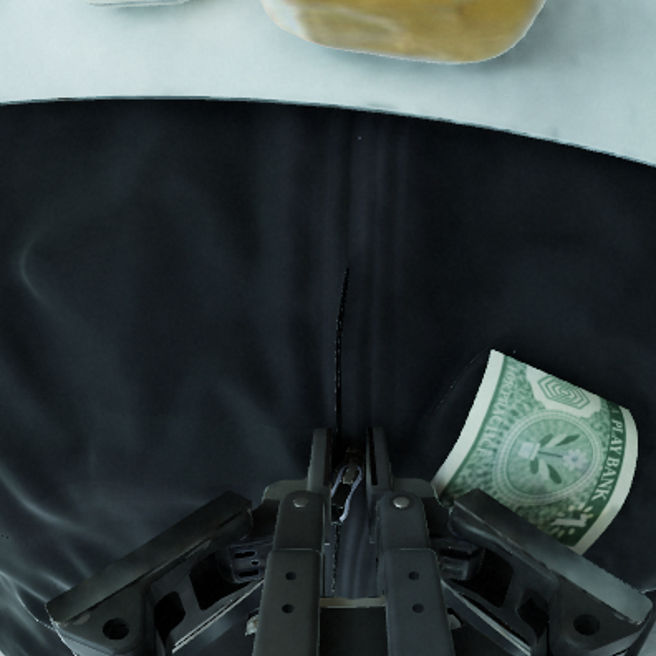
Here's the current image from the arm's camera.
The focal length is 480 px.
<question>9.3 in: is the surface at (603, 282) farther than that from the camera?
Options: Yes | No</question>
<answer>No</answer>
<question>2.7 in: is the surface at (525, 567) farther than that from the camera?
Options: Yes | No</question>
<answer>Yes</answer>
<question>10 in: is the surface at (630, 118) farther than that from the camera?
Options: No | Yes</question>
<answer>No</answer>
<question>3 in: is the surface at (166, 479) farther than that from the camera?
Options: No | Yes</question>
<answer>Yes</answer>
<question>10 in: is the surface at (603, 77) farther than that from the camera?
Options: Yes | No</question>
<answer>No</answer>
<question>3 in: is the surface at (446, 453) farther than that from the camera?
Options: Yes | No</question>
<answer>Yes</answer>
